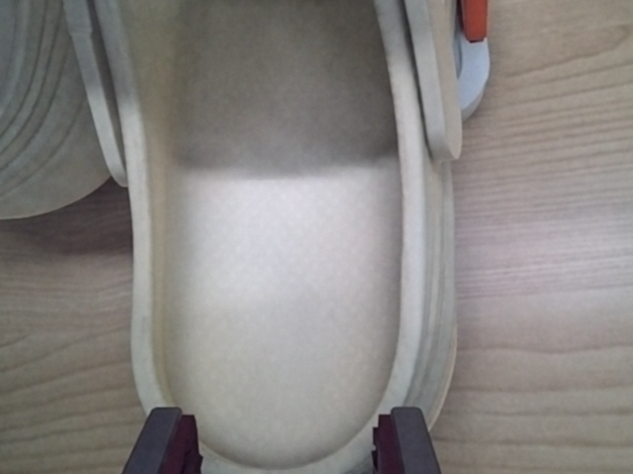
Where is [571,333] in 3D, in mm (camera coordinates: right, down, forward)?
(83, 31, 169)

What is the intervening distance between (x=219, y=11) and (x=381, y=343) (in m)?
0.128

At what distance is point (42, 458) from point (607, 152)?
233mm

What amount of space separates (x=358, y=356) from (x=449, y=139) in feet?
0.192

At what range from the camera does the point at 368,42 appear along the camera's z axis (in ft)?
0.550

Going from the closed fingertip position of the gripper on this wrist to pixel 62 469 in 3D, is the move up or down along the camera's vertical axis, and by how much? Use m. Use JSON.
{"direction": "down", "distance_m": 0.048}

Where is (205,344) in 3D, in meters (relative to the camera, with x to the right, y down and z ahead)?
(-0.030, 0.029, 0.141)

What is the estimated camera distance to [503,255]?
180 millimetres

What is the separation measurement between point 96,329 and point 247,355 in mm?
91

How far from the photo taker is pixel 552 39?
0.198 m

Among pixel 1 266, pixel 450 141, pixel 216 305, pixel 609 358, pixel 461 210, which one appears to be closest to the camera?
pixel 450 141

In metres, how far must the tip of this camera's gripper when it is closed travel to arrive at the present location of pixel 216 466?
0.035

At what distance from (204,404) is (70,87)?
11.5 centimetres

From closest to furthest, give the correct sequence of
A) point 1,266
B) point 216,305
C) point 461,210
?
point 216,305 → point 461,210 → point 1,266

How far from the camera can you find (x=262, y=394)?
0.136 m

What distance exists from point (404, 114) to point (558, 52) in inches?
4.45

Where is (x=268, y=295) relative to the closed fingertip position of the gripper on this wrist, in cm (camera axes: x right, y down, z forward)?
(-0.8, -2.1, 5.5)

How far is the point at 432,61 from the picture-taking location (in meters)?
0.112

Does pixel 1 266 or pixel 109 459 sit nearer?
pixel 109 459

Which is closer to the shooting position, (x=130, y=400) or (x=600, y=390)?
(x=600, y=390)

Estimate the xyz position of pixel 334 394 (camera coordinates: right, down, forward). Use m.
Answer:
(0.005, 0.040, 0.132)

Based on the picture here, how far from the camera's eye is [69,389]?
198mm

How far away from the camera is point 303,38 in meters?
0.175

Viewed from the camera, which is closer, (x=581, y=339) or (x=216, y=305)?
(x=216, y=305)

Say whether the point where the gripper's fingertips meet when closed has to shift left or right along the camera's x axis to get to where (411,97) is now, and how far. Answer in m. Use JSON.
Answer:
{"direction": "right", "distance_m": 0.027}

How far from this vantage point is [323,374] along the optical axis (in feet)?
0.444

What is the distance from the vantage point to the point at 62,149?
6.99 inches
